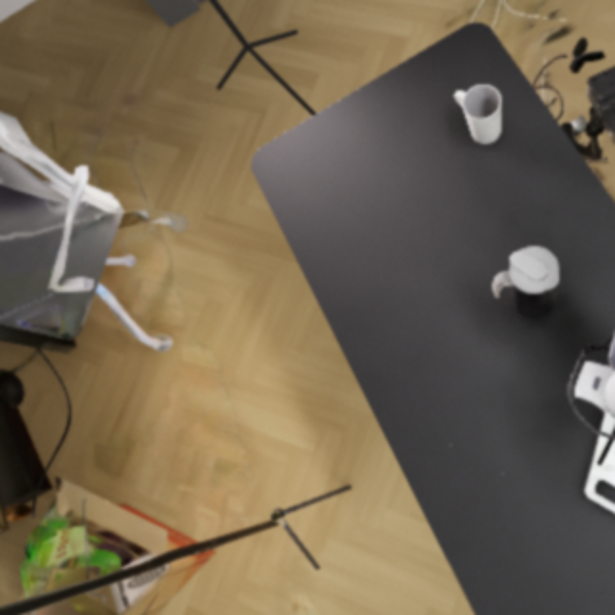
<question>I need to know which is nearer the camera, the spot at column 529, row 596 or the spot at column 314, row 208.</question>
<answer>The spot at column 529, row 596.</answer>
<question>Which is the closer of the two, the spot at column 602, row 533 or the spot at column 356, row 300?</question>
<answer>The spot at column 602, row 533.</answer>
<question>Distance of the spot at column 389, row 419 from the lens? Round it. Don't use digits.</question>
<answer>One hundred twenty-six centimetres.</answer>
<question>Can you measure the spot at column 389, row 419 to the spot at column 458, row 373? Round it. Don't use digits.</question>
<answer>Eighteen centimetres.</answer>
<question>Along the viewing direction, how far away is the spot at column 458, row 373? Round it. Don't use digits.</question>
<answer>One hundred twenty-two centimetres.</answer>
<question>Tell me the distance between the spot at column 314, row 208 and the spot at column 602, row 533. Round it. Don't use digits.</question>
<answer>Ninety-five centimetres.</answer>
